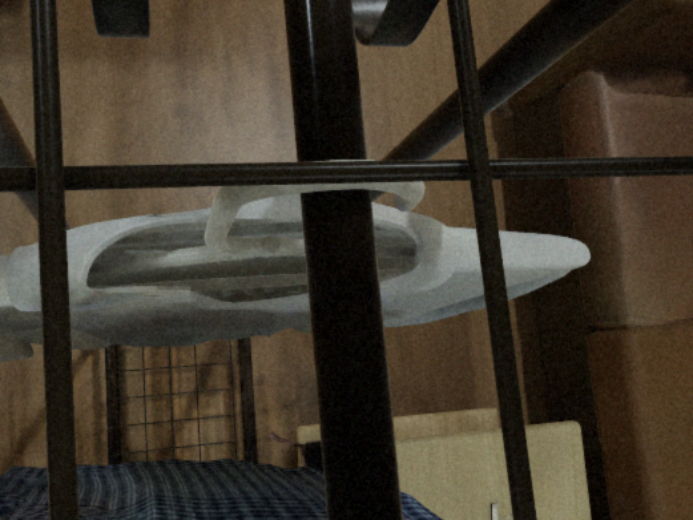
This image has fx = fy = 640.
Point (x=68, y=35) lies at roughly 1.55 m from the camera.
Along the camera's viewing axis, point (x=531, y=145) is 1.67 m out.
The distance from point (x=241, y=204) to point (x=595, y=436) is 1.51 m.
The straight-line distance between point (x=68, y=35) and point (x=491, y=329) is 1.72 m.
The photo places point (x=242, y=381) at a depth of 1.52 m.
The depth of point (x=241, y=204) is 0.15 m.
